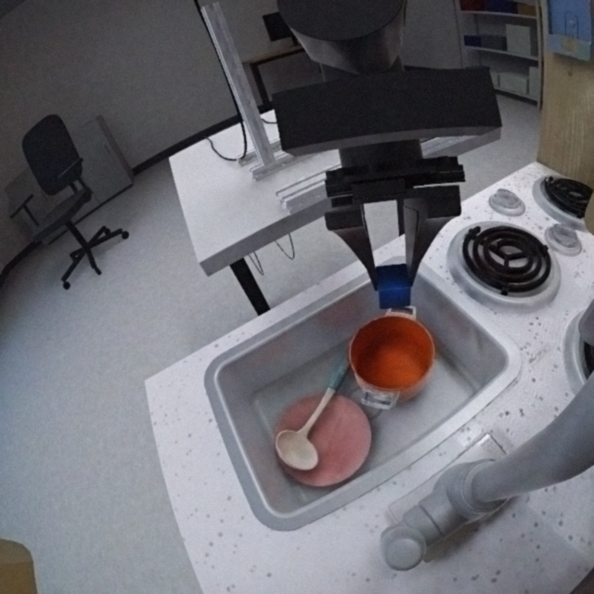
[request] Measure the straight-line distance from the ladle located at [288, 442] to the faucet handle located at [409, 554].
[A] 0.206 meters
[B] 1.940 meters
[C] 0.436 meters
[D] 0.919 meters
[reply] [A]
[request] The stove knob located at [559, 232] is how far from the camera?
[A] 0.467 meters
[B] 0.270 meters
[reply] [B]
[request] Is the camera more than 0.2 meters away from the ladle located at [288, 442]?
[A] No
[B] Yes
[reply] [B]
